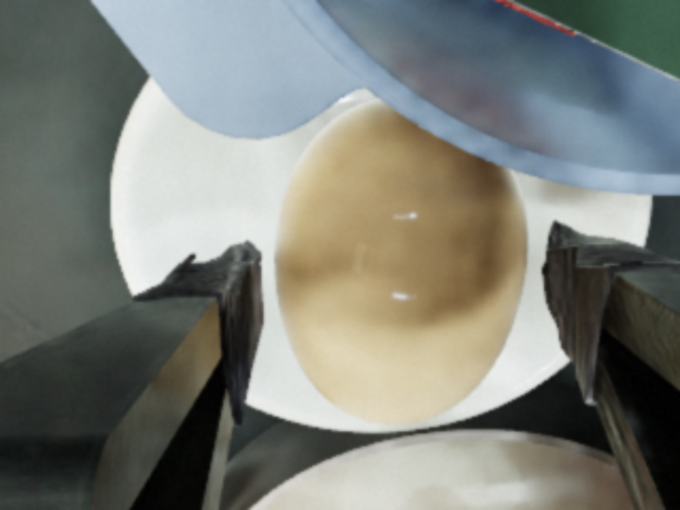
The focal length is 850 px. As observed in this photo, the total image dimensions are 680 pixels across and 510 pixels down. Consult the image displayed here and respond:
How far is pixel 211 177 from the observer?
158 millimetres

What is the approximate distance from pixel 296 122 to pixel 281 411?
9.5 centimetres

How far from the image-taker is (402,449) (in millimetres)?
183

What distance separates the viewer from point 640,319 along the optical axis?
11.0cm

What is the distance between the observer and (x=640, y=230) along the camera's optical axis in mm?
158

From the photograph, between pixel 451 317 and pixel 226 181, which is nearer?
pixel 451 317

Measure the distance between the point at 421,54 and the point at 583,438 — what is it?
0.110m

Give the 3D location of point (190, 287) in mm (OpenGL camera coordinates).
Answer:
(-21, -5, -122)

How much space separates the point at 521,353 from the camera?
0.578ft

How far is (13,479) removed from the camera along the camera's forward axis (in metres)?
0.073

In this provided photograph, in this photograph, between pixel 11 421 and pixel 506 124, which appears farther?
pixel 506 124

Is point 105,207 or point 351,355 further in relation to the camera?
point 105,207

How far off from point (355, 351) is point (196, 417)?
0.026 m

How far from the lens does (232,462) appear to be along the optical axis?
0.667 ft

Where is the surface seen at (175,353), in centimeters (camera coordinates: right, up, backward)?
(-1.9, -1.1, -9.7)

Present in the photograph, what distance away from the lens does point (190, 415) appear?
12.3 centimetres

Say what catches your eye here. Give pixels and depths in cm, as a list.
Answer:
- brown egg [370, 202]: 12.1 cm
